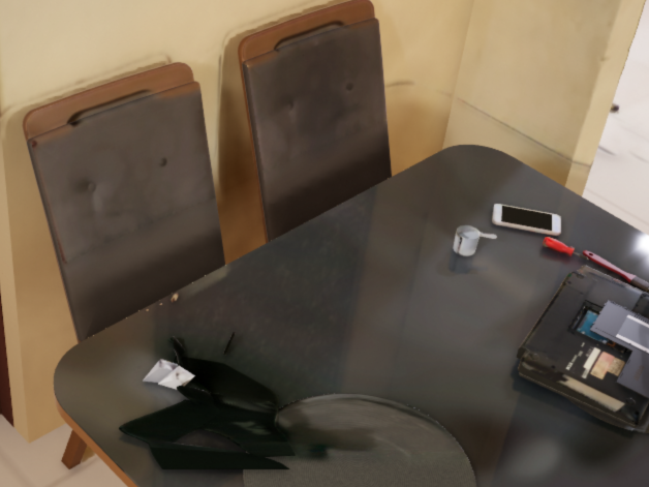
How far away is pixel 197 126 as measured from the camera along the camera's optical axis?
7.841 ft

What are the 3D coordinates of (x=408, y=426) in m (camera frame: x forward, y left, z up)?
(1.888, -0.145, -0.317)

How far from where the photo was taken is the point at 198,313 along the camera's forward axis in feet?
6.749

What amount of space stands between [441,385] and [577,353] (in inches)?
10.34

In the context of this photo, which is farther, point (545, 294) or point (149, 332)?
point (545, 294)

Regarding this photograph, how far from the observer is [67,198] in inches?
87.19

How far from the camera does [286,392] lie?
1922mm

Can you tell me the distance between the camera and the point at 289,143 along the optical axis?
2611mm

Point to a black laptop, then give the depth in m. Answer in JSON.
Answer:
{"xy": [586, 357], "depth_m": 2.026}

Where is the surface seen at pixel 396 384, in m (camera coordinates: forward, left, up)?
(1.970, -0.129, -0.254)

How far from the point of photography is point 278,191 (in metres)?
2.619

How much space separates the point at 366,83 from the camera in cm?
273.0

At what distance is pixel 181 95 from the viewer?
2343 millimetres

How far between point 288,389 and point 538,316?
548mm

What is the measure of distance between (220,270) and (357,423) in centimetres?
46.5

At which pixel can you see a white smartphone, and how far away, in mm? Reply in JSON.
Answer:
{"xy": [514, 218], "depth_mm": 2394}

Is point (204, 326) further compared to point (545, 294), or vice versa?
point (545, 294)

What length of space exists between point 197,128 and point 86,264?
0.388 metres
